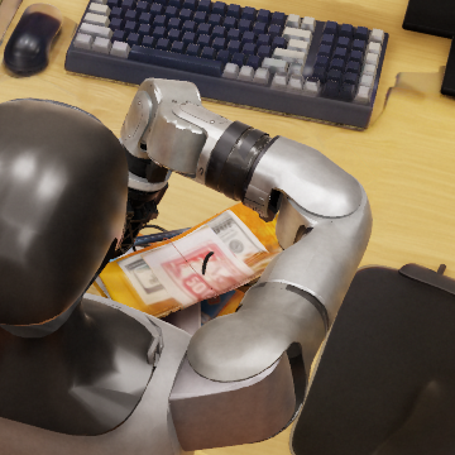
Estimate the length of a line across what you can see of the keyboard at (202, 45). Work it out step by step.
Physical size ~ 38.0 cm
Edges: (79, 22), (379, 80)
Size in the image = sqrt((379 - 79)**2 + (80 - 22)**2) = 306 px
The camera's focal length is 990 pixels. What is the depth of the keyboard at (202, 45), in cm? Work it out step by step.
Distance = focal length * physical size / size in the image = 990 * 38.0 / 306 = 122.9 cm
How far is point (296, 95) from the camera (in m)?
1.199
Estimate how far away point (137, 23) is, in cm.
126.6
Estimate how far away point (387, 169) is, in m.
1.164
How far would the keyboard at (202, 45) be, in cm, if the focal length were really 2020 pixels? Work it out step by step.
Distance = focal length * physical size / size in the image = 2020 * 38.0 / 306 = 250.8 cm
